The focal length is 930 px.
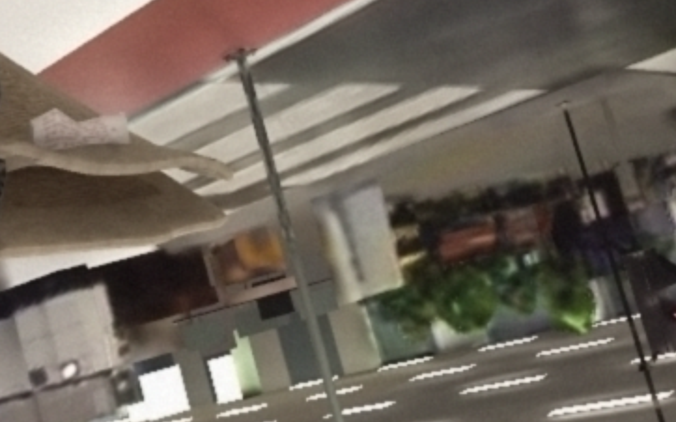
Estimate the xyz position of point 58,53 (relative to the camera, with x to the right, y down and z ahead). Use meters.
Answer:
(-0.171, -0.096, 0.558)

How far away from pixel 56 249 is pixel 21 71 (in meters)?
0.108

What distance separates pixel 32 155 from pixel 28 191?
0.126 feet

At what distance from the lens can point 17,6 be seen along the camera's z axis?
0.472 m

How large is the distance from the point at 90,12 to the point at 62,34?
0.032 metres

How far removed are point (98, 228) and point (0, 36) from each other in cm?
31.9

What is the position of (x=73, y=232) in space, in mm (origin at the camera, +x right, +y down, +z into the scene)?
(-64, 5, 223)

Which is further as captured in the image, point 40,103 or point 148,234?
point 40,103

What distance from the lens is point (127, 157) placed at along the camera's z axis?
232 millimetres

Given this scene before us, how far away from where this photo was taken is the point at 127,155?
0.766ft

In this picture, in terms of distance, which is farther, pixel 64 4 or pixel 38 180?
pixel 64 4

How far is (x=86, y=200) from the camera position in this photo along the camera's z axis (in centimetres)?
24.5

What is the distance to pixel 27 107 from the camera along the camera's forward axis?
0.855 feet

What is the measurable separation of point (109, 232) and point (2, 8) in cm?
28.6

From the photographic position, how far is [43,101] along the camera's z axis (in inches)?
10.64

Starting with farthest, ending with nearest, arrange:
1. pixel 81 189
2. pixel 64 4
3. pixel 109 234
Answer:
pixel 64 4
pixel 81 189
pixel 109 234

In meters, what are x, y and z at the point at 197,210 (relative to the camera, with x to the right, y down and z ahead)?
(-0.041, 0.000, 0.265)

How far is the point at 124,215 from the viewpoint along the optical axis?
24.6 centimetres

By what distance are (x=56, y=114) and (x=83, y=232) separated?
2.9cm

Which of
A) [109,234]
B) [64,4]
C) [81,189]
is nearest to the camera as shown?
[109,234]

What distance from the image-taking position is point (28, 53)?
21.39 inches

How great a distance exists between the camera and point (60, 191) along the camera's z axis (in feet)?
0.802
